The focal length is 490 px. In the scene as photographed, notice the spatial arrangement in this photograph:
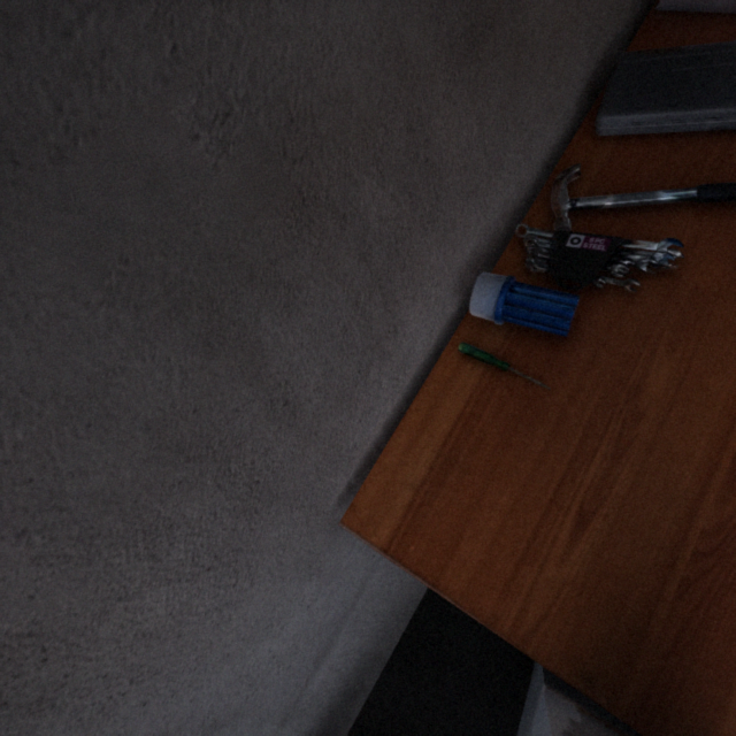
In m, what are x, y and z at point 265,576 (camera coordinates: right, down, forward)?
(-0.111, 0.225, 0.526)

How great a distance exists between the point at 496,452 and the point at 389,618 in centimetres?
63.7

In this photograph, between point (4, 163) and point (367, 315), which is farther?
point (367, 315)

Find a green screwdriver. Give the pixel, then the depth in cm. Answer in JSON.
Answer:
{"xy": [475, 354], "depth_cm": 59.8}

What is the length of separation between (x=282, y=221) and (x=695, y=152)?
59.2 centimetres

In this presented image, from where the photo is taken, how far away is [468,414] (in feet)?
1.905

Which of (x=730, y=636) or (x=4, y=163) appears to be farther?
(x=730, y=636)

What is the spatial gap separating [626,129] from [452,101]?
0.355 meters

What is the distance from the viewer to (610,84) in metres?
0.683

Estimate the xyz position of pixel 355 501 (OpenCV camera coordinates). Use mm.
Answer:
(-14, 159, 579)

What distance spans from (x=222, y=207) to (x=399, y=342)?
299 mm

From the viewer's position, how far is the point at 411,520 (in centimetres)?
55.0

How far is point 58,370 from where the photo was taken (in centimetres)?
25.9

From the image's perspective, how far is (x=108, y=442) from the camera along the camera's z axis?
0.990 feet

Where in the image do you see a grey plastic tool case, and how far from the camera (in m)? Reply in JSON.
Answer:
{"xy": [708, 84], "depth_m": 0.627}

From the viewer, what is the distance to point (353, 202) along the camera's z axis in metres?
0.400

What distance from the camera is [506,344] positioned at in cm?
60.4

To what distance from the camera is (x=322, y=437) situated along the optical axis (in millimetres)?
508

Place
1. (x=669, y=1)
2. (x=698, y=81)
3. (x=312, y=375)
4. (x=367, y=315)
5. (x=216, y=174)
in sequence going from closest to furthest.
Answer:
(x=216, y=174) < (x=312, y=375) < (x=367, y=315) < (x=698, y=81) < (x=669, y=1)
